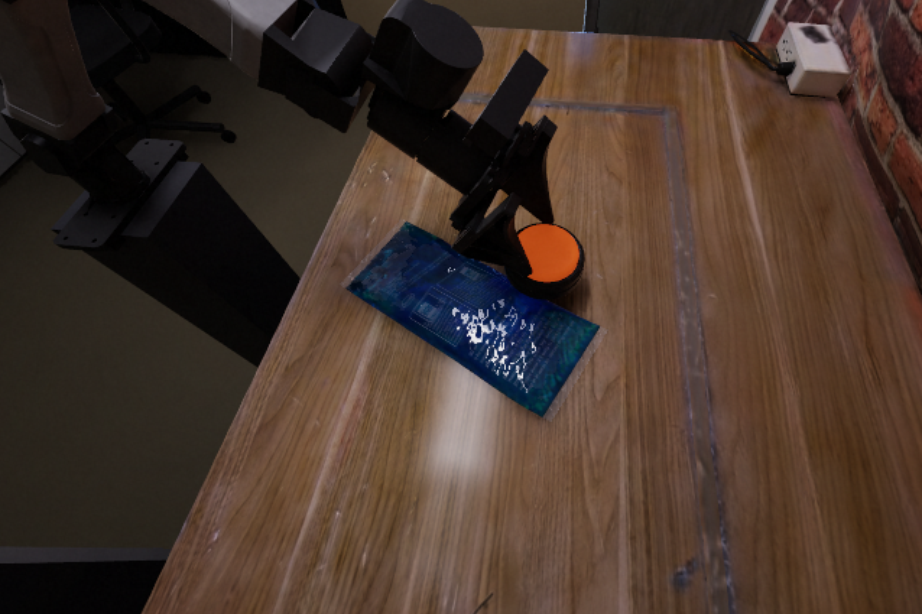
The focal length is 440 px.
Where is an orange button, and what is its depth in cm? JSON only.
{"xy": [542, 250], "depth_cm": 46.9}
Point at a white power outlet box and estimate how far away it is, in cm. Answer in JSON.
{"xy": [807, 55], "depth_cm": 69.0}
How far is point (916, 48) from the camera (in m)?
0.486
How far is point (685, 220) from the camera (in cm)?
57.4
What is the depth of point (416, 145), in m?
0.372
